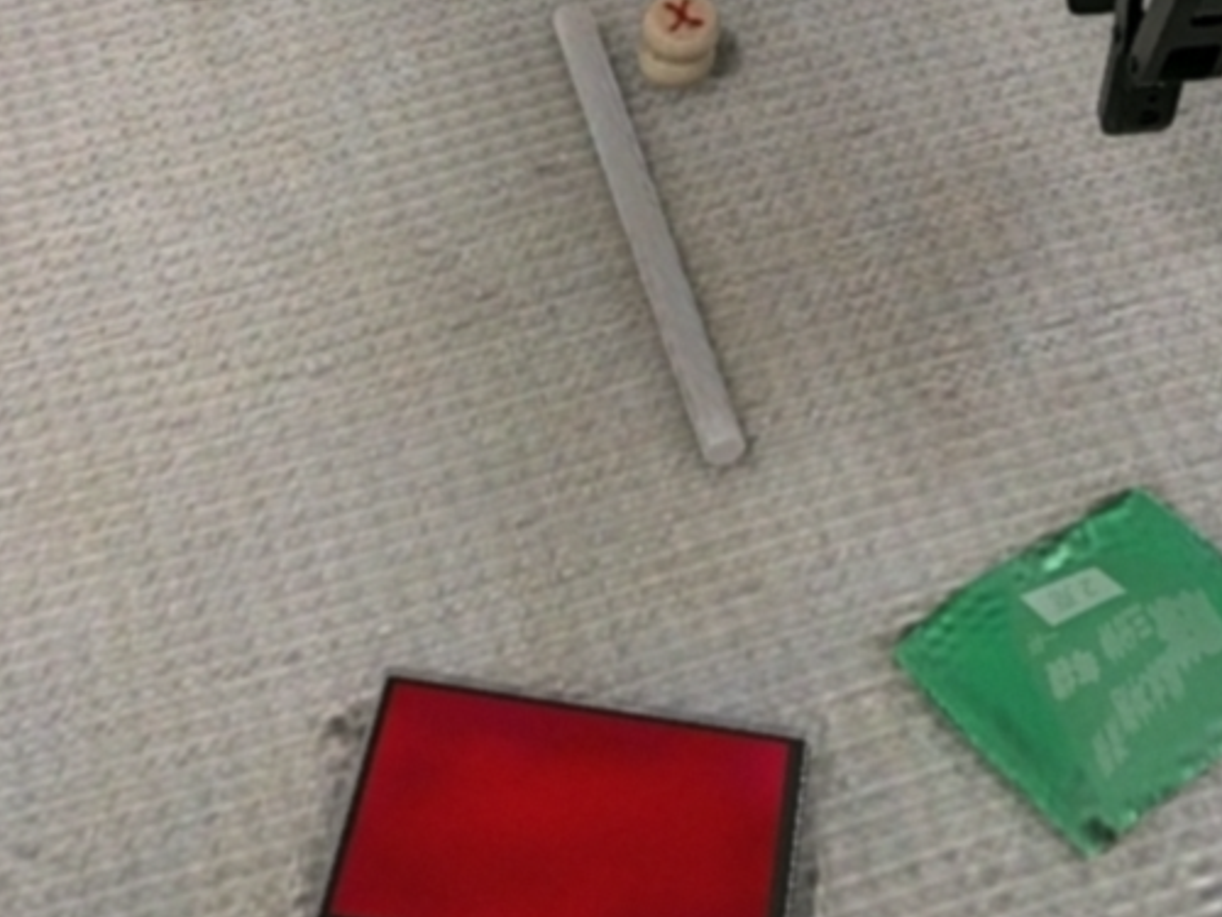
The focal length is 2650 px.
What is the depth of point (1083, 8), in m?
0.817
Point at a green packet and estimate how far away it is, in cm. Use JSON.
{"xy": [1105, 712], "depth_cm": 74.0}
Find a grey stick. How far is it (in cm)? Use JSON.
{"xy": [597, 84], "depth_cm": 86.4}
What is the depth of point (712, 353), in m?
0.809
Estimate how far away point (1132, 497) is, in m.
0.783
